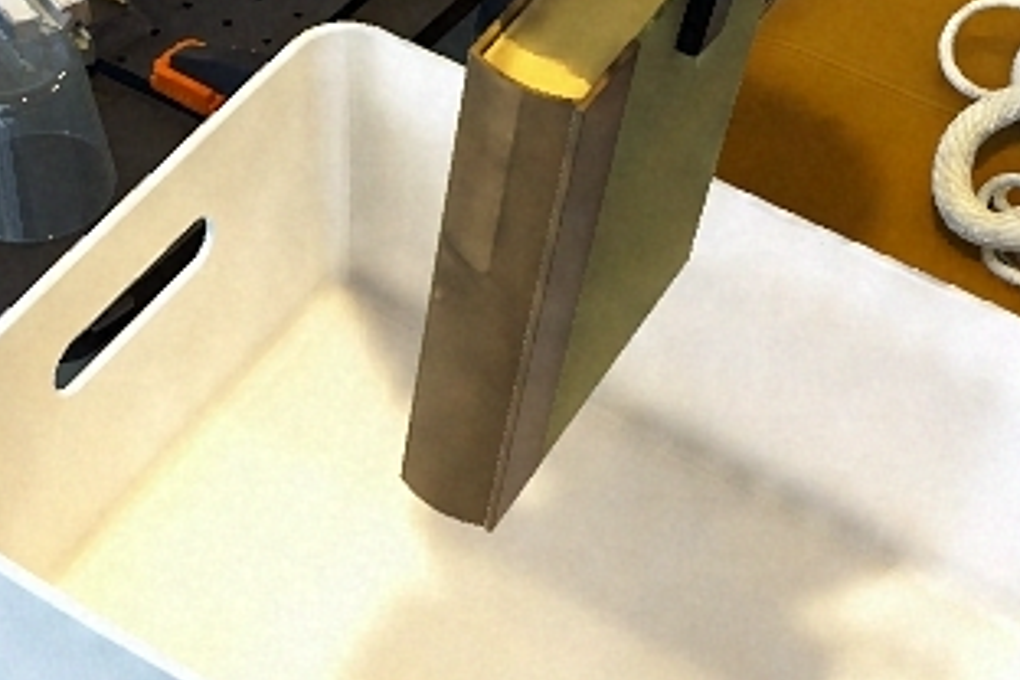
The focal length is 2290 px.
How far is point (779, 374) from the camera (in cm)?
94.1
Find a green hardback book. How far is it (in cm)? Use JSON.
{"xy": [501, 348], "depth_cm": 67.3}
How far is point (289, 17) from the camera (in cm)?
114.8
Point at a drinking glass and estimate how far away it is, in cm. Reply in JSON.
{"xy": [27, 152], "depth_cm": 101.1}
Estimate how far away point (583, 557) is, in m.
0.956
